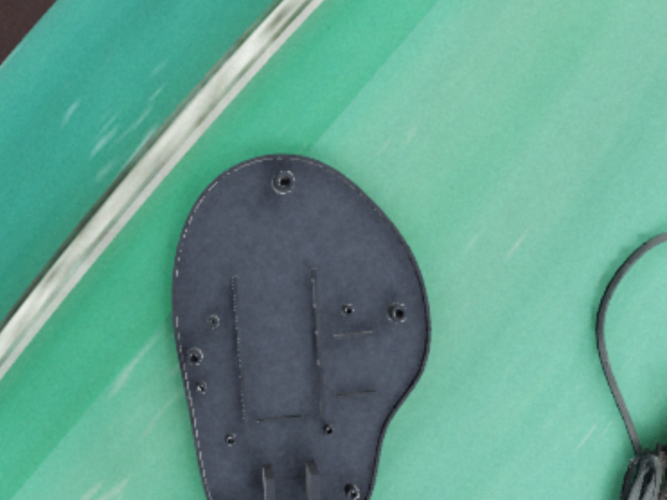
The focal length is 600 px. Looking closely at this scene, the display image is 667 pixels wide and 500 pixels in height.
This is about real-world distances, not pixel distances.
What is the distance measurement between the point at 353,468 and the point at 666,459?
0.379ft

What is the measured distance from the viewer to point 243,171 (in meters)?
0.161

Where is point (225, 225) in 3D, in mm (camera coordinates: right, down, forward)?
(-29, -7, 160)

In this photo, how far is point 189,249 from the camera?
0.159 metres

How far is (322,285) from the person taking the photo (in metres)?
0.166

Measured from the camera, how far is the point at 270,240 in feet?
0.534

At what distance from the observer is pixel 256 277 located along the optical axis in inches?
6.39

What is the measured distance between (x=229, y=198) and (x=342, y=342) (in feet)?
0.167

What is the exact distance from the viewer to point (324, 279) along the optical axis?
6.53 inches

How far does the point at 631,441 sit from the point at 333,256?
0.417 feet

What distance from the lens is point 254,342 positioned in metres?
0.163

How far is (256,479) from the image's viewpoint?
164mm

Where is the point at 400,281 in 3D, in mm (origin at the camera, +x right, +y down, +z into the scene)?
(19, 9, 170)

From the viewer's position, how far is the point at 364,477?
17.0cm

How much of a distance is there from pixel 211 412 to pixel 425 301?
0.223 feet

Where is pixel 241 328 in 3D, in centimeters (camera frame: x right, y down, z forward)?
(-2.5, 2.1, 16.2)
